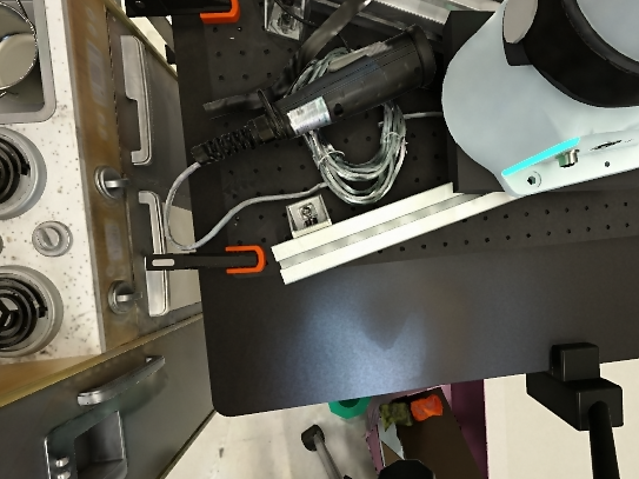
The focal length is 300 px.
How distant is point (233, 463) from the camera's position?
3.389 ft

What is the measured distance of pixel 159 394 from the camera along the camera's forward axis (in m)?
0.634

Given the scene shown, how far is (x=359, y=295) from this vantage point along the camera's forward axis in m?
0.343

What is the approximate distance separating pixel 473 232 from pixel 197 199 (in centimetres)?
31.3

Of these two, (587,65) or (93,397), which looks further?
(93,397)

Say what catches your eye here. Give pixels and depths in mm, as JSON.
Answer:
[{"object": "grey cable", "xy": [323, 155], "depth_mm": 330}, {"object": "black cylinder", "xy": [377, 82], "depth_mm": 293}]

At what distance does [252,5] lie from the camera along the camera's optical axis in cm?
36.3

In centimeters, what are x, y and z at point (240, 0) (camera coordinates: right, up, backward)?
(-7.5, 25.0, -36.4)

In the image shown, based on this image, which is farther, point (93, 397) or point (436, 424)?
point (436, 424)

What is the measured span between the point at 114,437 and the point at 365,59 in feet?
2.137

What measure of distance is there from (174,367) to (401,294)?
0.583 metres

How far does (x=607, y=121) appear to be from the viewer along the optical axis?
0.185 m

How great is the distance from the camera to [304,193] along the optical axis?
0.339 metres

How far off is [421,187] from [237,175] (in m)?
0.203

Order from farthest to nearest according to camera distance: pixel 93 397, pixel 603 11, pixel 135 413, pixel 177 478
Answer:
pixel 177 478 > pixel 135 413 > pixel 93 397 > pixel 603 11

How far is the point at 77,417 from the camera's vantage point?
0.455 metres

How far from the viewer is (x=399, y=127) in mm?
317

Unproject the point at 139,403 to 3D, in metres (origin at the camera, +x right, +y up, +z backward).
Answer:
(-0.309, -0.299, -0.577)
